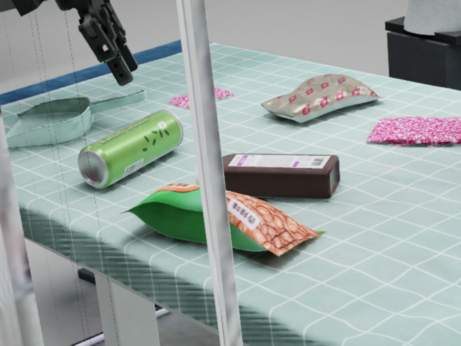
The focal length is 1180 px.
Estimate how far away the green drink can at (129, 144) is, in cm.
144.8
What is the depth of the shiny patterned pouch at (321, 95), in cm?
169.8
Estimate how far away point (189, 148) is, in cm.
152.5
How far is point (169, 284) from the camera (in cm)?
120.3
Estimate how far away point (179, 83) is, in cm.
180.9
